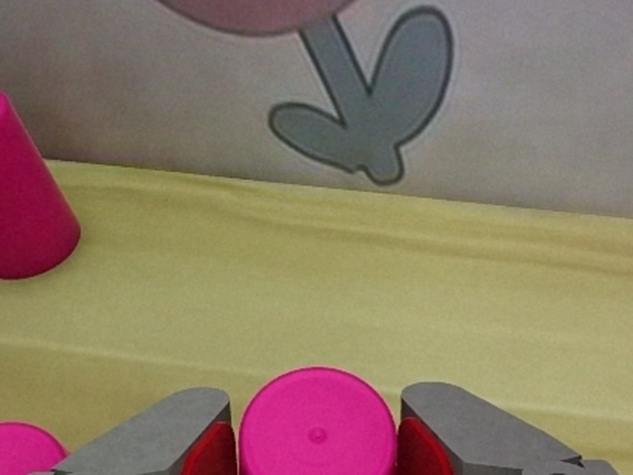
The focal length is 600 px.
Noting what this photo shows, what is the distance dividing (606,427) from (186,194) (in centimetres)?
26.0

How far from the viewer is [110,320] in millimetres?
303

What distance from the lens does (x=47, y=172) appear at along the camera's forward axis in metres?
0.314

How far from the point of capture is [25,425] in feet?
0.565

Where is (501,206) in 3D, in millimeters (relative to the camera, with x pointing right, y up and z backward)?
(112, 18, -365)

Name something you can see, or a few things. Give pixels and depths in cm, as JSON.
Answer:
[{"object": "pink cup", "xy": [349, 437], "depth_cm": 15.8}]

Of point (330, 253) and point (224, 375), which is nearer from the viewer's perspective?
point (224, 375)

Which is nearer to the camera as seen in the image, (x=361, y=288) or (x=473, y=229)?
(x=361, y=288)

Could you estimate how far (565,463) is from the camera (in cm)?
12.6

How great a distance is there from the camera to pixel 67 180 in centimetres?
37.6

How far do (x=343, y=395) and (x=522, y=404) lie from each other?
0.142 metres

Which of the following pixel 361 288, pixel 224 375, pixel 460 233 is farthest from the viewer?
pixel 460 233

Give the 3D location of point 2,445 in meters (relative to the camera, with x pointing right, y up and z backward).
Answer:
(-0.091, -0.060, -0.168)

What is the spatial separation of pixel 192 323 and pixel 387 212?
13.4cm

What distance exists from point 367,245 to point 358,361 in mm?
77

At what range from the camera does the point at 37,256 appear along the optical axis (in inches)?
12.42

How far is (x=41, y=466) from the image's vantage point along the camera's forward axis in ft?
0.538

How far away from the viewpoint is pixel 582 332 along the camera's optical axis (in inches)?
11.85
